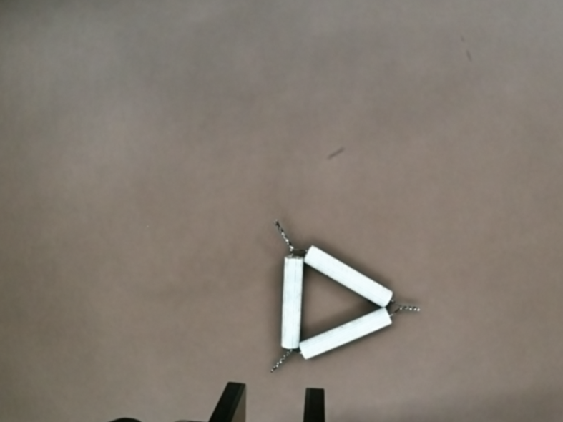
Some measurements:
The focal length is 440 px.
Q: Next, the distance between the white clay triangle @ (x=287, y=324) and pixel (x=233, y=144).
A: about 4.3 in
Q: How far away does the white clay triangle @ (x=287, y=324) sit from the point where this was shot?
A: about 9.7 in
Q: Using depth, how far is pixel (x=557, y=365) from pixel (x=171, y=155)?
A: about 11.4 in
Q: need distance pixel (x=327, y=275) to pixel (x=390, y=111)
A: about 4.1 in
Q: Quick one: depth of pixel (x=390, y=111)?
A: about 9.9 in
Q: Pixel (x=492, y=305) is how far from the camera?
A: about 9.7 in
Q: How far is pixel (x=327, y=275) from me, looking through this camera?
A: about 10.0 in
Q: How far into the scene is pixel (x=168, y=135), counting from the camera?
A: about 10.3 in
